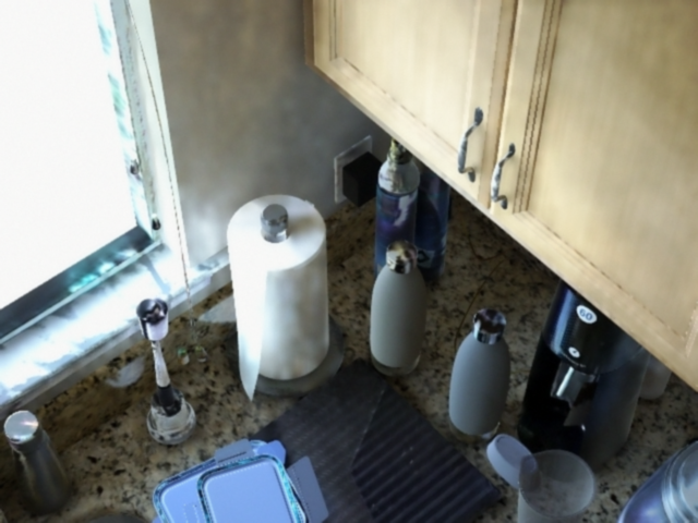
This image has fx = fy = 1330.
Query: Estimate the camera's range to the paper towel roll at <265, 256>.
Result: 1.86 m
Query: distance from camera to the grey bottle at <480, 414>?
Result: 1.93 m
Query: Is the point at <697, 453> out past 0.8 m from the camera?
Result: yes
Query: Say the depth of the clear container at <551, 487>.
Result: 1.88 m
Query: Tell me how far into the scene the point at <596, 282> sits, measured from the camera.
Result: 1.53 m
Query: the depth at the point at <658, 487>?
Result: 1.83 m
